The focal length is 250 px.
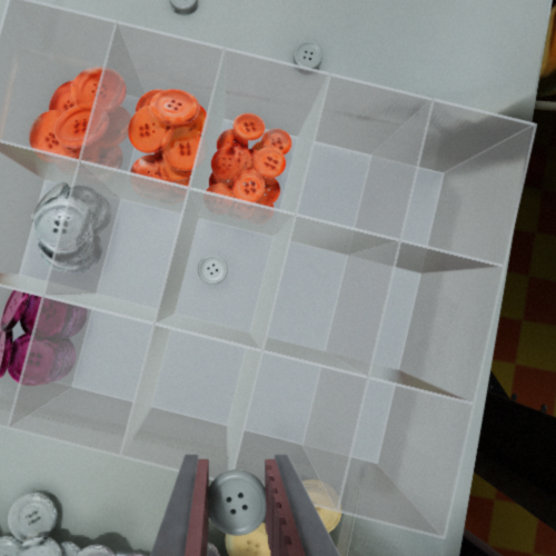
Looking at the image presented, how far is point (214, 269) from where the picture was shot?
0.457 feet

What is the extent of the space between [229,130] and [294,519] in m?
0.161

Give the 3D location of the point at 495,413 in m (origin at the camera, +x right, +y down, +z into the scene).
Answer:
(0.393, 0.260, 0.669)

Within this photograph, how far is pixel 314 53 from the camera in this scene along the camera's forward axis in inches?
6.33

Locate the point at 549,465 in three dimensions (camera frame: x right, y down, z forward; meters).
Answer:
(0.388, 0.286, 0.545)

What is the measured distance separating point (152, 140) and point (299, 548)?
16.2 centimetres

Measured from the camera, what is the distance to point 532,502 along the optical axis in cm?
58.0

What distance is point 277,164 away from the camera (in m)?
0.139

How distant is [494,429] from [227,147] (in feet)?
2.429

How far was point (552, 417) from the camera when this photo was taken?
0.619 meters

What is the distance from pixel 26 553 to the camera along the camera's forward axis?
10.1cm

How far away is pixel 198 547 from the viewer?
4.5 cm

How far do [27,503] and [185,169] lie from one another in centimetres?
20.7

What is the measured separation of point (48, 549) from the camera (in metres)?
0.105
